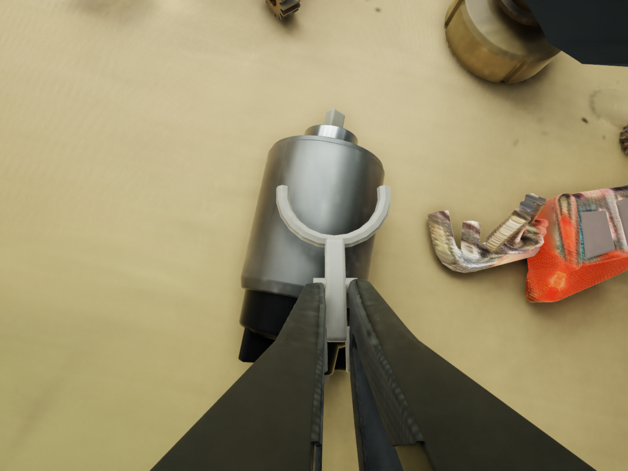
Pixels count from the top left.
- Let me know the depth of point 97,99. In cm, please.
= 17.8
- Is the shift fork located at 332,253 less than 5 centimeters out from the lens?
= nope
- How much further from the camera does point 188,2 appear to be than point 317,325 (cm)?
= 11.8
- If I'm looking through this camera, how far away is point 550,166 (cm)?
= 19.3
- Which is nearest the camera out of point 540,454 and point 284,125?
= point 540,454
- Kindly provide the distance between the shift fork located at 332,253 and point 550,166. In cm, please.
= 15.0
